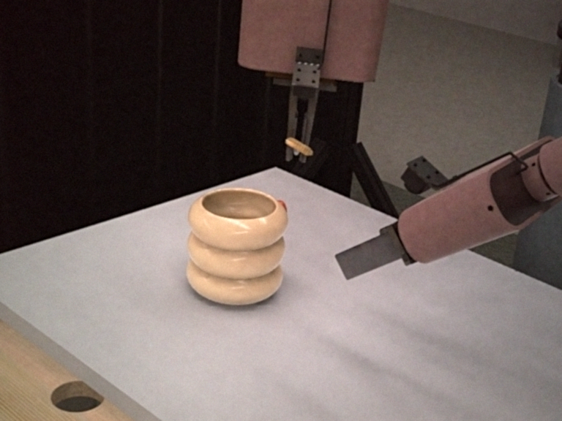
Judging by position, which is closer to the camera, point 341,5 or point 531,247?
point 341,5

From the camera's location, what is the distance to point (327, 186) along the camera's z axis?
241.5 centimetres

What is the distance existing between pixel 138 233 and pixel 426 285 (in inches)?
13.69

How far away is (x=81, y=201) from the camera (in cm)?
221.1

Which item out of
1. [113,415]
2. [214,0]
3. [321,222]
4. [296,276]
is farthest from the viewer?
[214,0]

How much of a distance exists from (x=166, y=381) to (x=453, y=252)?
11.36 inches

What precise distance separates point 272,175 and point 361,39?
1.297 ft

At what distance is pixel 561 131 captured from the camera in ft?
4.00

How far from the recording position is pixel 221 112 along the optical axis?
253.4 centimetres

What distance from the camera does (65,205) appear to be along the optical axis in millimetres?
2173

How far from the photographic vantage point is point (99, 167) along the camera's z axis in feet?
7.38

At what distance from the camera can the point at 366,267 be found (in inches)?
33.02

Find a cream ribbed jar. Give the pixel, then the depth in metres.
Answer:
(224, 265), 0.946 metres

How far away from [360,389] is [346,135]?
1546 millimetres

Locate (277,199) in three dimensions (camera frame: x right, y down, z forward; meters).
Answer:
(-0.004, -0.015, 1.242)

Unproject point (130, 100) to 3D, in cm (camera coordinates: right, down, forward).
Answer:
(-36.5, -26.7, 224.9)

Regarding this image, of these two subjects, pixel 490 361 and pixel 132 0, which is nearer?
pixel 490 361

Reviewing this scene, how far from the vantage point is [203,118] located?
2462mm
